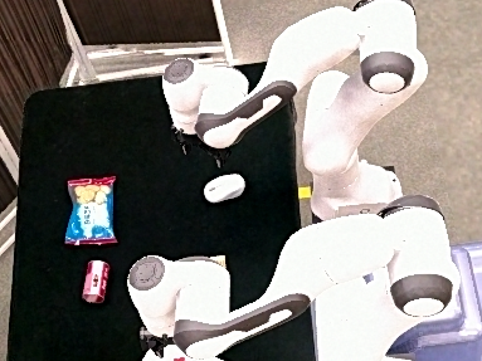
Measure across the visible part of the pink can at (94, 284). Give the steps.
Real size ≈ 10.3 cm
Edges: (92, 302), (99, 260)
Apparent size = sqrt((99 - 92)^2 + (302 - 260)^2) = 43 px
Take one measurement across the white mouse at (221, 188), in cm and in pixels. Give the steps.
Real size ≈ 10.5 cm
Edges: (203, 193), (244, 182)
Apparent size = sqrt((244 - 203)^2 + (193 - 182)^2) = 42 px
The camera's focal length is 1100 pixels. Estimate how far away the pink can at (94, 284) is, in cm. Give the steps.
Depth = focal length * real size / apparent size = 1100 * 10.3 / 43 = 263.5 cm
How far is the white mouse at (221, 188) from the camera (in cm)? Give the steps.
Depth = focal length * real size / apparent size = 1100 * 10.5 / 42 = 275.0 cm
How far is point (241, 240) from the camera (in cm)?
268.2
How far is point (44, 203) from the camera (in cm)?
281.9
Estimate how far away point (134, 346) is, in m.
2.566
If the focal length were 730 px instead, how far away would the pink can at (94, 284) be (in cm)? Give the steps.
Depth = focal length * real size / apparent size = 730 * 10.3 / 43 = 174.9 cm
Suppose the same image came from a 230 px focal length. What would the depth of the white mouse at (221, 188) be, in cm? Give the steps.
Depth = focal length * real size / apparent size = 230 * 10.5 / 42 = 57.5 cm
